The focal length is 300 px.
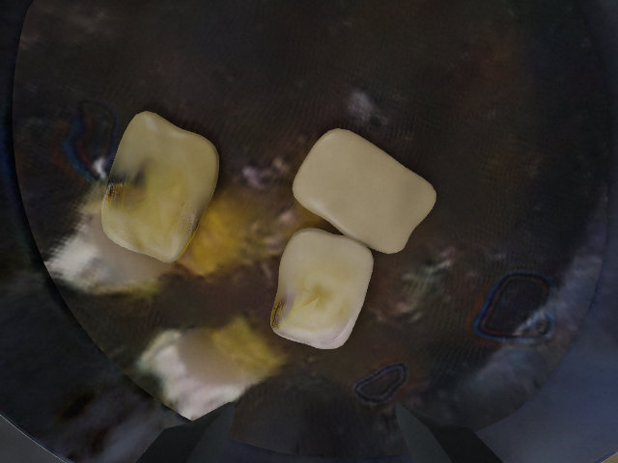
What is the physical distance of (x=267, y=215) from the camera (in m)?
0.17

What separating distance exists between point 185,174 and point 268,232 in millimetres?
54

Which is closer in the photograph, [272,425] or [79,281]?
[79,281]

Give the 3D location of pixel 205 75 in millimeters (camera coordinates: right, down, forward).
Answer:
(-53, -80, 153)

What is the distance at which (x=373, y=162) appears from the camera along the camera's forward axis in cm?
15.7

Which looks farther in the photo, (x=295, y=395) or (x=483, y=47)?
(x=295, y=395)

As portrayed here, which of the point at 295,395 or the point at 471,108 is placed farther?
the point at 295,395

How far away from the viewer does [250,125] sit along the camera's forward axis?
0.16m

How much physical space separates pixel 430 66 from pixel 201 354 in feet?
0.70

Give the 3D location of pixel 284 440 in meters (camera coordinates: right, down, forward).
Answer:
(-0.015, 0.131, 0.186)

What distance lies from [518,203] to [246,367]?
190 millimetres

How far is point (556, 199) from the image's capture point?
0.556ft

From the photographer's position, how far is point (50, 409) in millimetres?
149

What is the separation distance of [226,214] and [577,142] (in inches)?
7.77

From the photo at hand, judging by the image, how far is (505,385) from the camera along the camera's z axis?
0.605 ft

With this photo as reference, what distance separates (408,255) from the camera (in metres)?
0.17

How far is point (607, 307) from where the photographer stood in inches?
6.66
